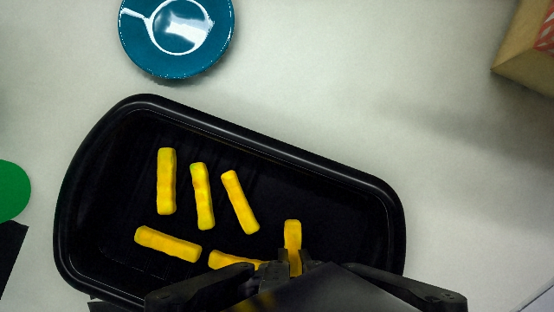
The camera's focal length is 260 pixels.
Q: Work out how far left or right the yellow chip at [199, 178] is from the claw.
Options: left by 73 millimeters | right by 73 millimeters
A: left by 73 millimeters
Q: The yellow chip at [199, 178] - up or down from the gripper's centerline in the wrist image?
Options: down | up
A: up
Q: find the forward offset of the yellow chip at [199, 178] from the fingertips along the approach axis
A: 11 millimeters
